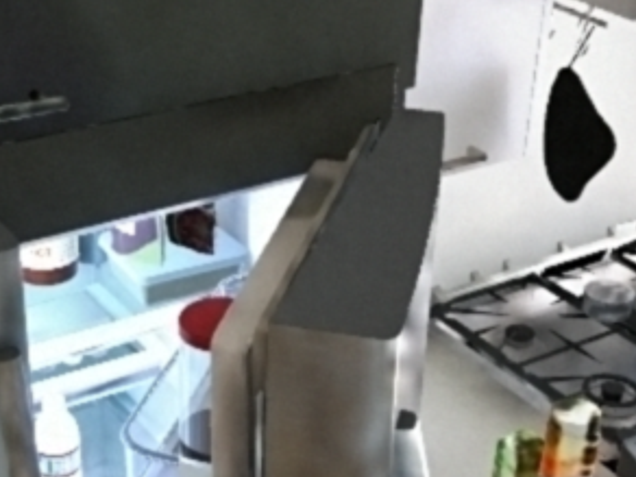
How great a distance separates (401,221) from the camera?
1.109 metres

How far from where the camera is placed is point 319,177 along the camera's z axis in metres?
1.294

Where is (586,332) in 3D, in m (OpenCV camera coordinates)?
(0.550, 0.192, 2.695)

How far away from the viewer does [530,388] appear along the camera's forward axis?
98.33 inches

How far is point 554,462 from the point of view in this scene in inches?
86.97

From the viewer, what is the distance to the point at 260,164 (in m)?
1.296

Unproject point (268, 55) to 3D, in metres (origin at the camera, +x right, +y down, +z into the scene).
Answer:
(-0.047, -0.174, 1.256)

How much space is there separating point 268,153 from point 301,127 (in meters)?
0.043

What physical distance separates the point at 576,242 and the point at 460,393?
55.7cm

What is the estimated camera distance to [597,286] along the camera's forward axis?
2.580 meters

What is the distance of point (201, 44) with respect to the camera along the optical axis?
47.53 inches

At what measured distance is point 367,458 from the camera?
985mm
